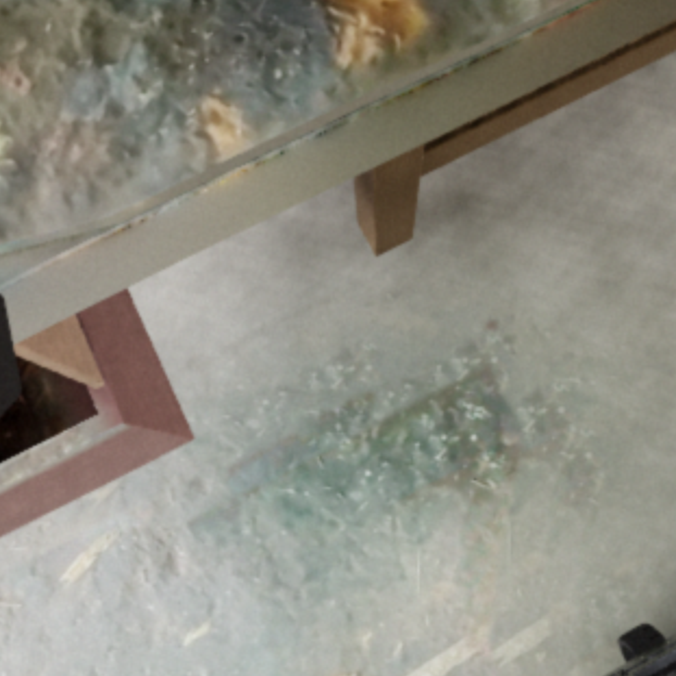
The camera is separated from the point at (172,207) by 362 mm.
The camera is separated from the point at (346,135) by 379 mm.
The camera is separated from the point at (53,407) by 947 mm.
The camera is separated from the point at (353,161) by 412 mm.
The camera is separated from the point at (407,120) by 396 mm.
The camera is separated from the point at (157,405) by 850 mm.
